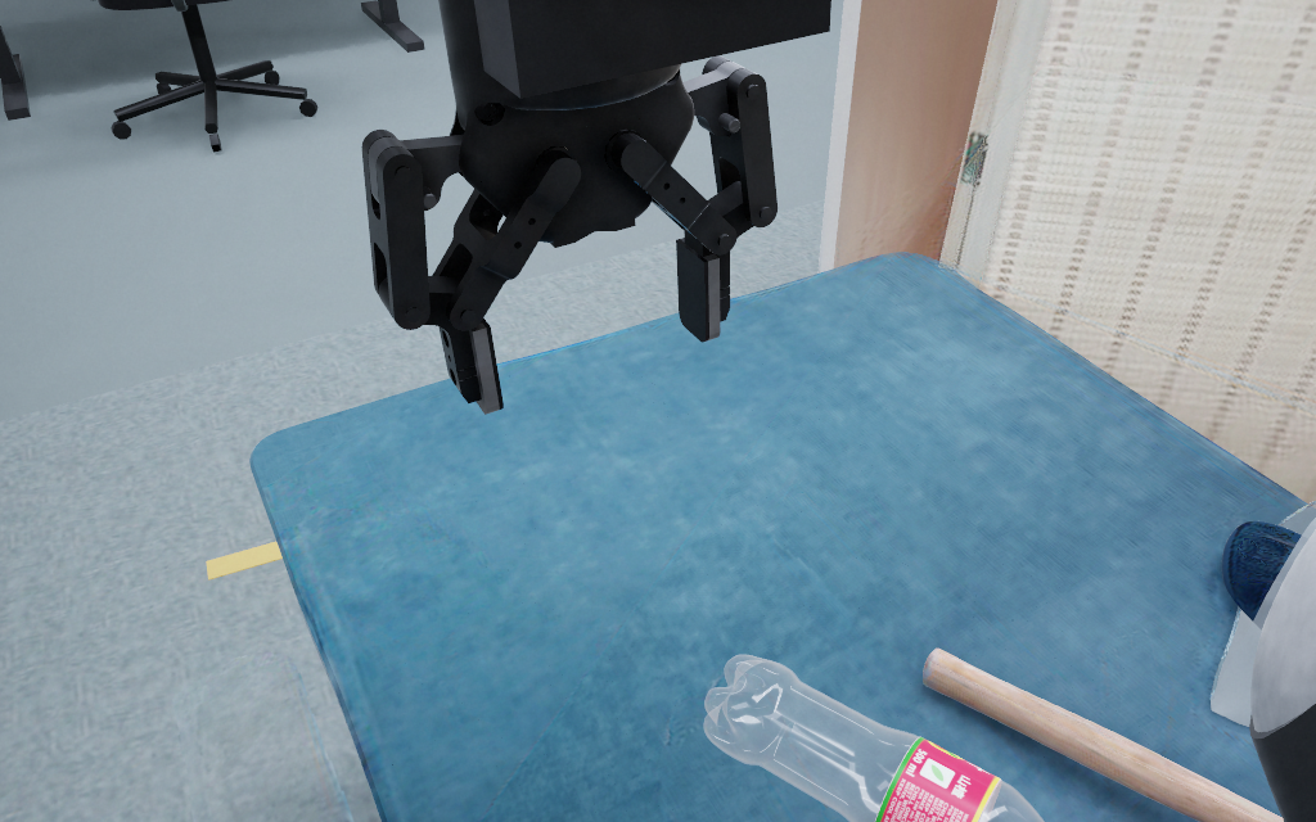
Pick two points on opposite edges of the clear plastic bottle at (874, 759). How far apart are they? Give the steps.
Actual size ≈ 5.5 cm
Edge pixels: (844, 817), (891, 728)
Size in pixels = √((891 - 844)² + (817 - 728)²) = 101 px
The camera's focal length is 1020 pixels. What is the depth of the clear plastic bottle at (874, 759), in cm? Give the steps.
Distance = focal length · actual size / size in pixels = 1020 · 5.5 / 101 = 55.5 cm
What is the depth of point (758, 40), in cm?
26.7
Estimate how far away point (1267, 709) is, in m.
0.192
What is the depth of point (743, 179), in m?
0.372
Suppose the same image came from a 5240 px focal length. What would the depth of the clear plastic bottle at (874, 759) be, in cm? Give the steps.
Distance = focal length · actual size / size in pixels = 5240 · 5.5 / 101 = 285.3 cm
